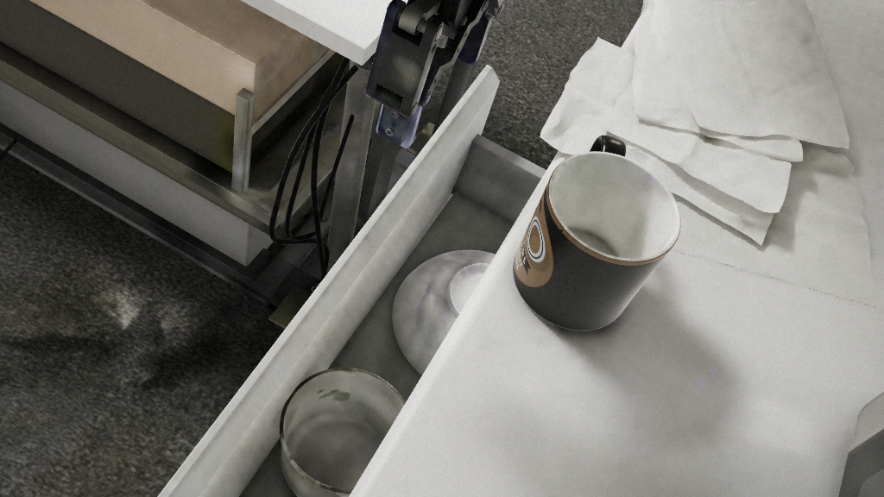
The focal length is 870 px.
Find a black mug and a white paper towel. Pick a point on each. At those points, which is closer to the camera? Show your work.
Black mug: at (568, 261), depth ≈ 55.6 cm
White paper towel: at (650, 64), depth ≈ 78.4 cm
Depths: 55.6 < 78.4
Answer: black mug
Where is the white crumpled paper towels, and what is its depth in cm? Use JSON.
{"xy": [778, 72], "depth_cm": 80.8}
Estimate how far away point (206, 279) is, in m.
1.603
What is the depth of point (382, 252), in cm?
73.4
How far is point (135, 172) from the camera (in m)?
1.495
